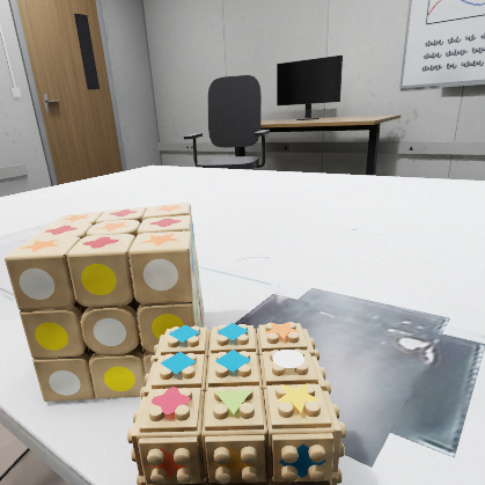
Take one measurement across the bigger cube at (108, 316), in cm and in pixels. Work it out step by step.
Physical size ≈ 11.8 cm
Edge pixels: (95, 211), (118, 397)
Size in pixels = √((118 − 95)² + (397 − 211)²) = 187 px
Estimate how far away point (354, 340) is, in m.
0.261
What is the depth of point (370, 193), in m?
0.642
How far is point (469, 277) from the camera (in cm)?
33.7
